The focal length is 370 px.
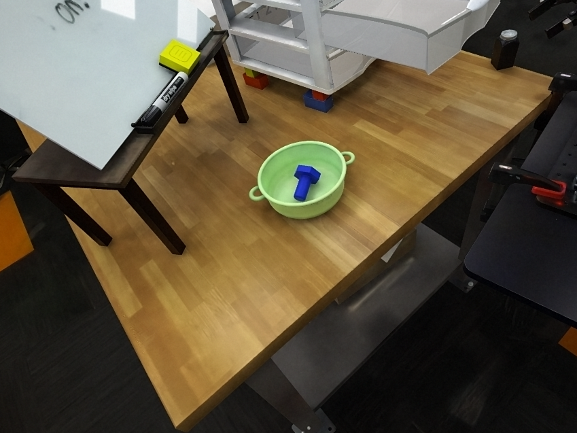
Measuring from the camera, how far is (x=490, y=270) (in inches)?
20.02

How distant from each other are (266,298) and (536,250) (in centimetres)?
39.7

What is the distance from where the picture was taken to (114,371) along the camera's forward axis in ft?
4.355

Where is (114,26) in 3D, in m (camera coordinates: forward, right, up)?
(0.590, -0.271, 0.295)

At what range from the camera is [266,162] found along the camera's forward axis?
0.672 metres

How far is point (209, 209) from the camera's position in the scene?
708mm

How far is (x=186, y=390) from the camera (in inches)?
19.75

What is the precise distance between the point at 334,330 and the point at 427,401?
330 mm

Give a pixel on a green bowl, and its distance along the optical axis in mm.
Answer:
(281, 191), 693 mm

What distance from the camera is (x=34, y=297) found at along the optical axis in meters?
1.631

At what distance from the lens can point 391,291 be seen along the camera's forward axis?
1156mm

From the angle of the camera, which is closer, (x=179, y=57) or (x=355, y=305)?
(x=179, y=57)

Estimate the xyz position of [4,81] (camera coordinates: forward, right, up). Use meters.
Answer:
(0.468, -0.349, 0.165)

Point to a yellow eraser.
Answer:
[179,55]

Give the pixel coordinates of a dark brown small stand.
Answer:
(64, 169)

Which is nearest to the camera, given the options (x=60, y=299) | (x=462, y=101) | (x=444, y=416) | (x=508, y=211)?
(x=508, y=211)

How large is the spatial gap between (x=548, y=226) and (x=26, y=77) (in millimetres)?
743

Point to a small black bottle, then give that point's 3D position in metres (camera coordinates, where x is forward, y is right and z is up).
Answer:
[502,50], at (0.744, 0.436, 0.337)

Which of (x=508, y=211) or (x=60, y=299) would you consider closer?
(x=508, y=211)

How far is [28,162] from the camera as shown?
0.574 metres

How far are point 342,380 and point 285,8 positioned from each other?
0.923 meters
